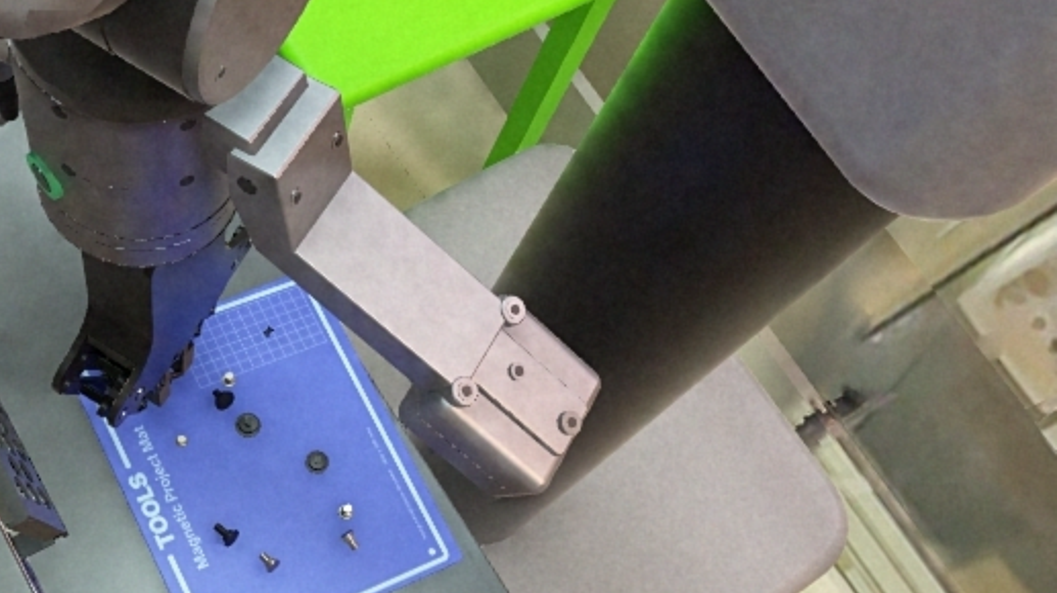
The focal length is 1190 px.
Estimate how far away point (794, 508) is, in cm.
105.0
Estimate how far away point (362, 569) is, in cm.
48.1
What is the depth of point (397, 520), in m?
0.491
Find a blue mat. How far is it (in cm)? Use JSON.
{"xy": [258, 489], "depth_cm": 48.5}
